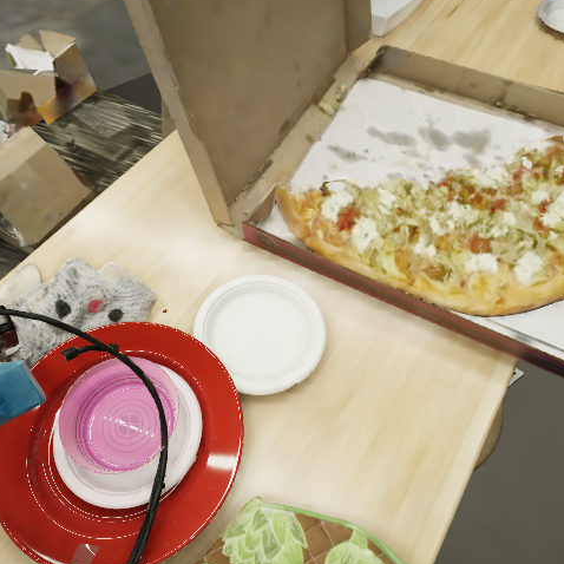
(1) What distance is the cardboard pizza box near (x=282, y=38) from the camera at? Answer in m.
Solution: ~0.666 meters.
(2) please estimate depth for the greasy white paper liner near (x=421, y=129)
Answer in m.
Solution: ~0.775 meters.
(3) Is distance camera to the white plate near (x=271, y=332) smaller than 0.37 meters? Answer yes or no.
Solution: No.
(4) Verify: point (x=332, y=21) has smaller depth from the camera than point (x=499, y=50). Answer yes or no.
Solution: Yes.
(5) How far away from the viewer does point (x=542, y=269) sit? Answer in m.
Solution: ~0.609 meters.
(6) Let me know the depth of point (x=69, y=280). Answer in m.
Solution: ~0.583 meters.
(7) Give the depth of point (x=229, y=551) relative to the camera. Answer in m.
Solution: ~0.402 meters.
